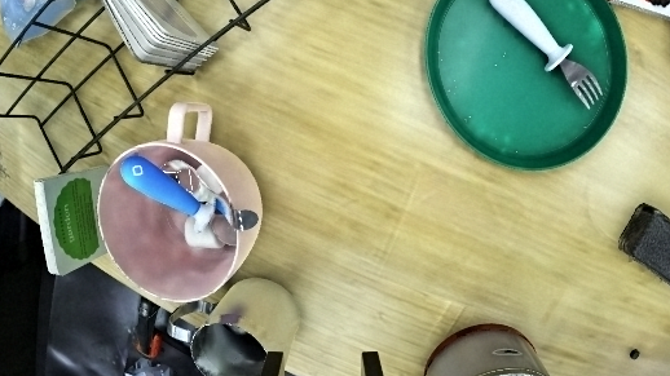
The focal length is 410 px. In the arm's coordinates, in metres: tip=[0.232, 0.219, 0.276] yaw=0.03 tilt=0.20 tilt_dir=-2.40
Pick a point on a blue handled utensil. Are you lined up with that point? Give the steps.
Blue handled utensil: pixel (159, 185)
Spot straight below the gripper: (356, 240)
Error right in the picture ≈ -0.146 m
Error up in the picture ≈ 0.056 m
Picture right, in the arm's axes = (cos(yaw), sin(yaw)) = (cos(0.03), sin(0.03)) = (1.000, 0.030)
Picture up, in the arm's axes = (-sin(yaw), cos(yaw)) = (-0.030, 1.000)
Move = error right × picture right + error up × picture up = -0.146 × (1.000, 0.030) + 0.056 × (-0.030, 1.000) = (-0.148, 0.052) m
Target = tip + move = (0.232, 0.219) + (-0.148, 0.052) = (0.084, 0.271) m
Length of the move = √((-0.148)² + 0.052²) = 0.157 m
Lined up (within 0.02 m)? 0.157 ≥ 0.02, so no
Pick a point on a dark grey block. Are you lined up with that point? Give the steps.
Dark grey block: pixel (668, 257)
Spot straight below the gripper: (356, 240)
Error right in the picture ≈ 0.302 m
Error up in the picture ≈ -0.015 m
Picture right, in the arm's axes = (cos(yaw), sin(yaw)) = (cos(0.03), sin(0.03)) = (1.000, 0.030)
Picture up, in the arm's axes = (-sin(yaw), cos(yaw)) = (-0.030, 1.000)
Move = error right × picture right + error up × picture up = 0.302 × (1.000, 0.030) + (-0.015) × (-0.030, 1.000) = (0.302, -0.006) m
Target = tip + move = (0.232, 0.219) + (0.302, -0.006) = (0.534, 0.213) m
Length of the move = √(0.302² + (-0.006)²) = 0.302 m
Lined up (within 0.02 m)? 0.302 ≥ 0.02, so no
